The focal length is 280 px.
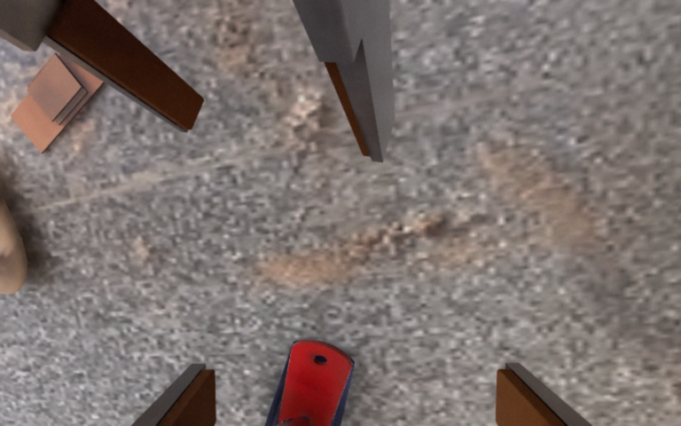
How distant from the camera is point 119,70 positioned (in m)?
0.09

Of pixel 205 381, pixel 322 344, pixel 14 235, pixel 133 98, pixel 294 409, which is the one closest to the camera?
pixel 205 381

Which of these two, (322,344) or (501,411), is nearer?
(501,411)

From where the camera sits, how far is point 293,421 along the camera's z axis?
137mm

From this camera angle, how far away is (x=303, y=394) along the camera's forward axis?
0.15 metres

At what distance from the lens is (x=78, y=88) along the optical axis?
0.17 m

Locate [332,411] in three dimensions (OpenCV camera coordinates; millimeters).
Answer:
(-4, 110, 155)

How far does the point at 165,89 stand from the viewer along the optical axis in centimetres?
10.1

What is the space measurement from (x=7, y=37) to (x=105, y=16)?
23 mm

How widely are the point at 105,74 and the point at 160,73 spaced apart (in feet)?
0.05

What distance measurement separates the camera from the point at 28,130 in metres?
0.18

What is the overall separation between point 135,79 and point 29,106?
15.9cm

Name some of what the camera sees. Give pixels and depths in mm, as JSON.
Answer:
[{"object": "square shim", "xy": [58, 90], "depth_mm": 169}, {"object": "red plane iron", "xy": [312, 382], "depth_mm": 147}]

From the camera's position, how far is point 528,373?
0.07 m

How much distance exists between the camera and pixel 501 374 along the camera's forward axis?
0.07m

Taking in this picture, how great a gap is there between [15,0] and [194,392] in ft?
0.33

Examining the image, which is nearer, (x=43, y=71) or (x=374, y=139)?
(x=374, y=139)

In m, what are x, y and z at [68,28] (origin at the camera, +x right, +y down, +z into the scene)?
(-0.072, -0.048, 0.073)
